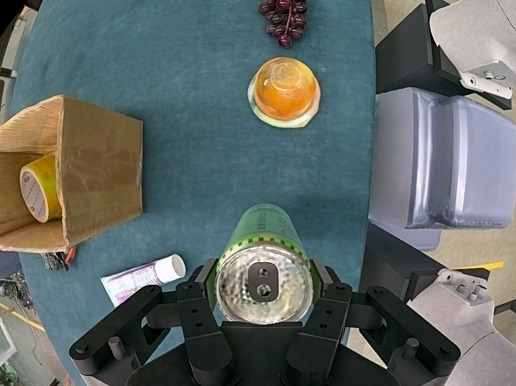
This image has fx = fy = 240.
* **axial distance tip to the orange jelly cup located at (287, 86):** 10.5 cm
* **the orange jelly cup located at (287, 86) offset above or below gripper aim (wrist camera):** 15.5 cm up
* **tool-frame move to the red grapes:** 1.5 cm to the right, 28.9 cm up, 14.8 cm forward
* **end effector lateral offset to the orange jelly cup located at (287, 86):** 2.2 cm to the right
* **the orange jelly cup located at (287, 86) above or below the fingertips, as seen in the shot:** above
